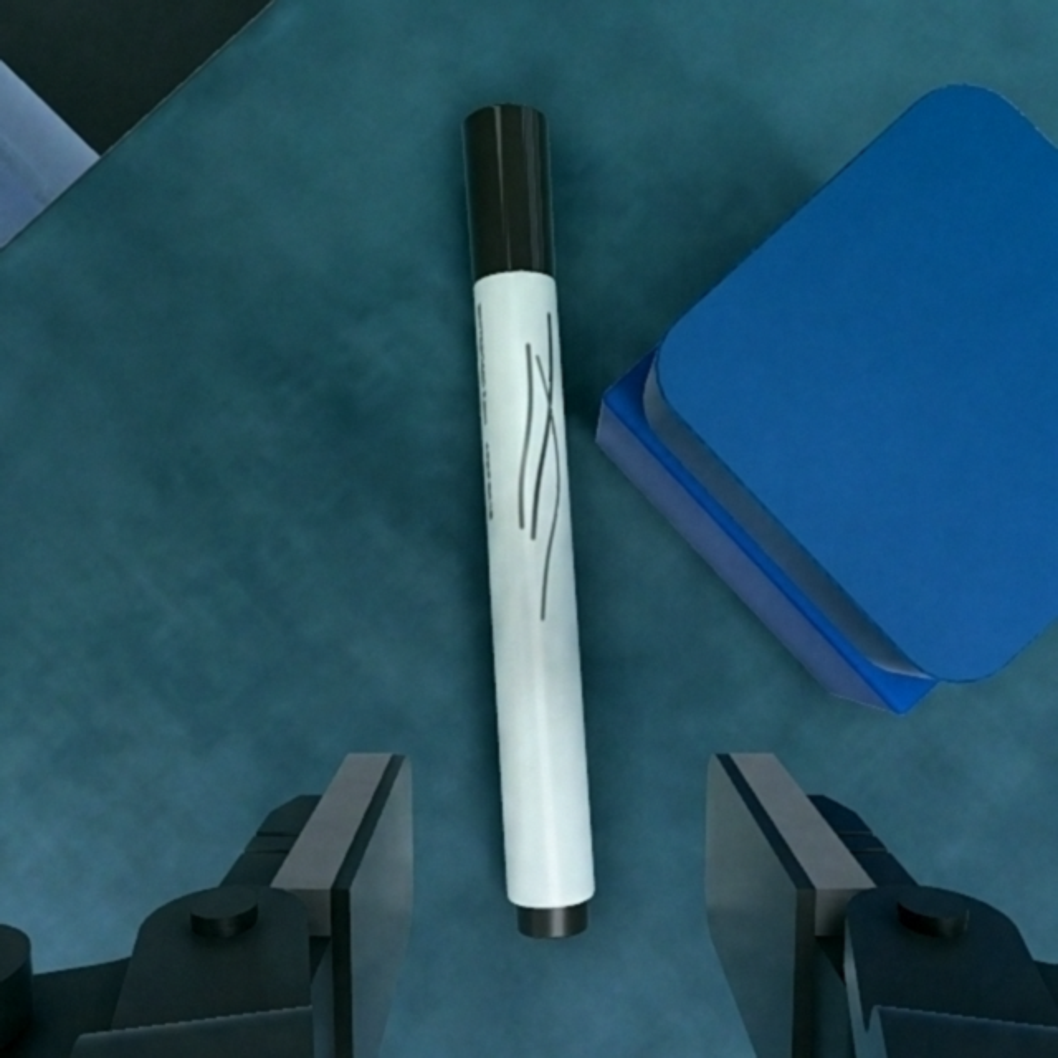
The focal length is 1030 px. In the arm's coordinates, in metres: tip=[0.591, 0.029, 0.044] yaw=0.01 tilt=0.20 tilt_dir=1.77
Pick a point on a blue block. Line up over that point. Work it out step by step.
Blue block: pixel (908, 569)
Where the gripper would land: (563, 772)
Offset right in the picture ≈ 0.044 m
Offset up in the picture ≈ 0.034 m
Picture right, in the arm's axes = (cos(yaw), sin(yaw)) = (cos(0.01), sin(0.01)) = (1.000, 0.010)
Picture up, in the arm's axes = (-sin(yaw), cos(yaw)) = (-0.010, 1.000)
Move = offset right * picture right + offset up * picture up = 0.044 * (1.000, 0.010) + 0.034 * (-0.010, 1.000) = (0.044, 0.034) m
New position = tip + move = (0.591, 0.029) + (0.044, 0.034) = (0.635, 0.063) m
Distance to move = sqrt(0.044^2 + 0.034^2) = 0.056 m
Lined up before the move (within 0.02 m)? 0.056 >= 0.02, so no
